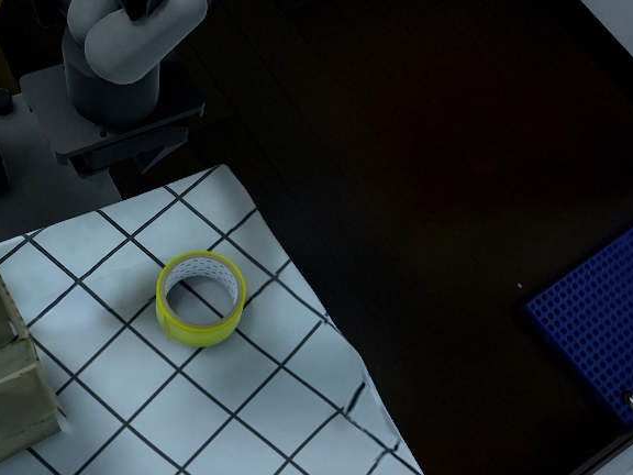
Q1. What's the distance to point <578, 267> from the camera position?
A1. 1.60 m

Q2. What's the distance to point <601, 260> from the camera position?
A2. 1.62 m

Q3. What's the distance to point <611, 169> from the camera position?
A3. 1.78 m

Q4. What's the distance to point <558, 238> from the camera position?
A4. 1.66 m

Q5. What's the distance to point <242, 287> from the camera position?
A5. 0.82 m

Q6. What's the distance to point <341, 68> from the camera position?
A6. 1.76 m

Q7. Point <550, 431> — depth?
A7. 1.44 m

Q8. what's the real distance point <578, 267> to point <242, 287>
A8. 0.99 m

